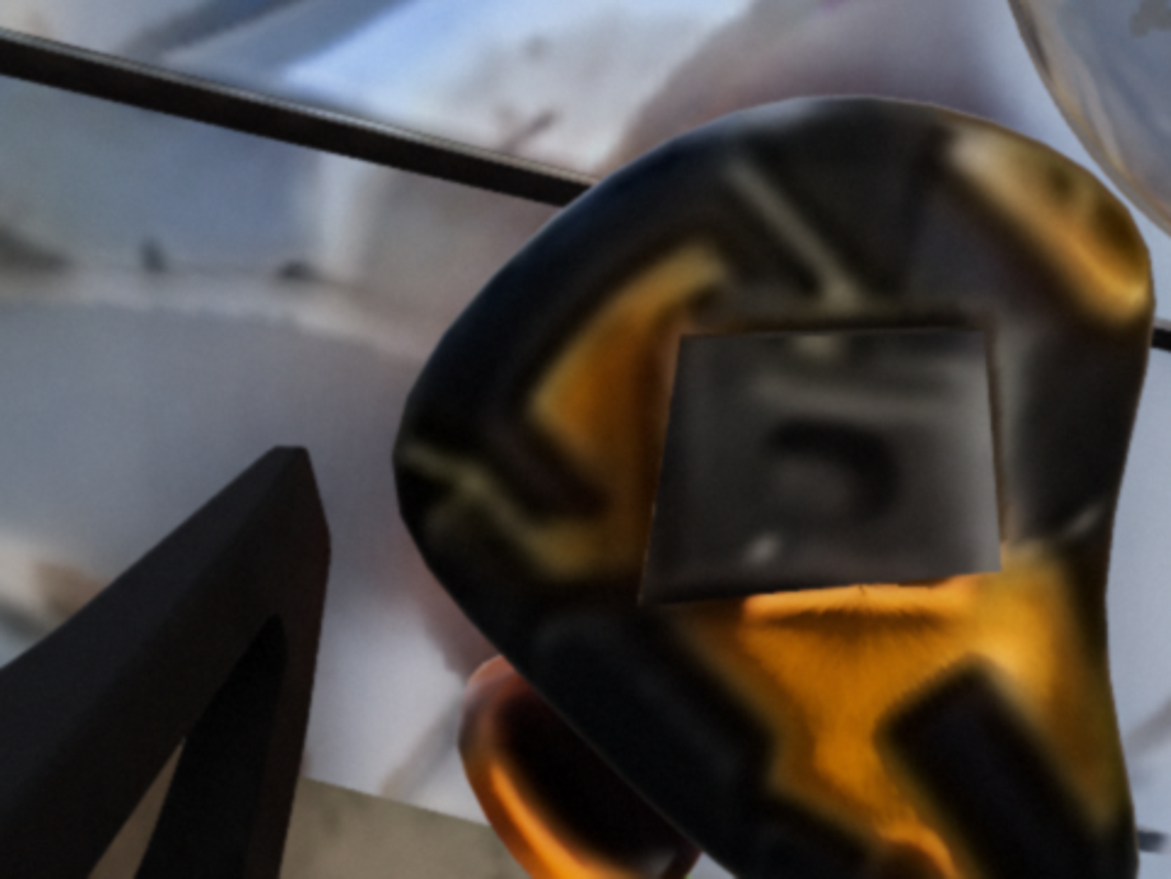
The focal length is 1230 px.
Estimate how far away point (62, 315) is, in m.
0.146
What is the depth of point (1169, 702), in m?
0.149
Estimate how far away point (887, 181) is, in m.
0.108
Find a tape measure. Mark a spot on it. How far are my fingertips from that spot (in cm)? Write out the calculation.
Where the fingertips would meet: at (801, 493), depth ≈ 11.5 cm
Tape measure: at (833, 456), depth ≈ 10.8 cm
Forward = object depth - fingertip depth = 10.8 - 11.5 = -0.7 cm
Right of the fingertips ≈ 0.2 cm
Down from the fingertips ≈ -0.4 cm
Total distance = √(forward² + right² + down²) = √((-0.7)² + 0.2² + (-0.4)²) = 0.8 cm
